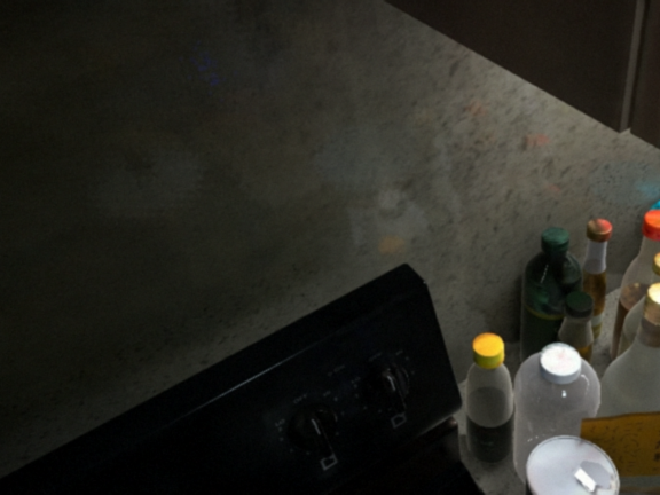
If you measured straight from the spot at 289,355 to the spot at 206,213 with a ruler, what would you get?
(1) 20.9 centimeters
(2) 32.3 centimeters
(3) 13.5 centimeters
3
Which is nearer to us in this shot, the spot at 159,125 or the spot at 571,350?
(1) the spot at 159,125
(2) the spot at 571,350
1
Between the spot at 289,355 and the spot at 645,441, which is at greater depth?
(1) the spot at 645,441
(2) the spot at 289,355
1
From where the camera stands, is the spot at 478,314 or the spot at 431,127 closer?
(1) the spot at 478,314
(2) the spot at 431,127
2
